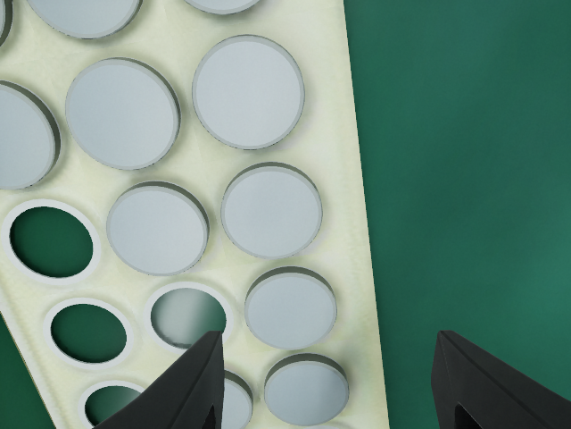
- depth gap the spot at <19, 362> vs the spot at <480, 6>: 4.2 cm
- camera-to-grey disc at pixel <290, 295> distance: 14.5 cm
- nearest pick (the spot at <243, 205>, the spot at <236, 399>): the spot at <243, 205>
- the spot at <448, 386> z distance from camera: 9.8 cm
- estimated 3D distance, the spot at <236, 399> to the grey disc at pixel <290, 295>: 4.2 cm
